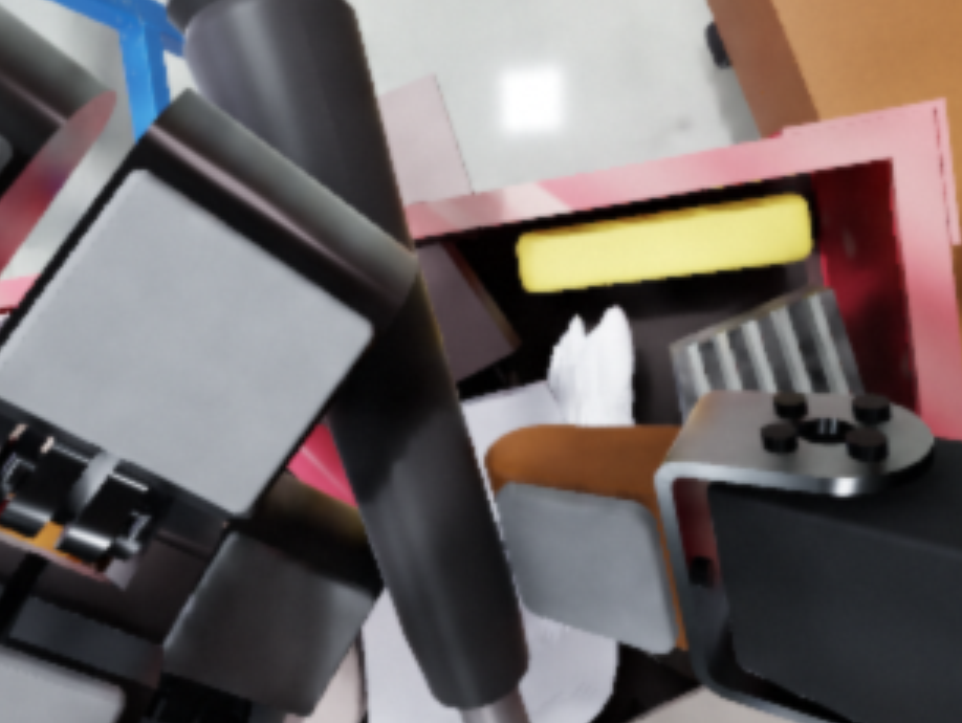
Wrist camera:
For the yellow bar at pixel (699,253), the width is 1.6 centimeters.
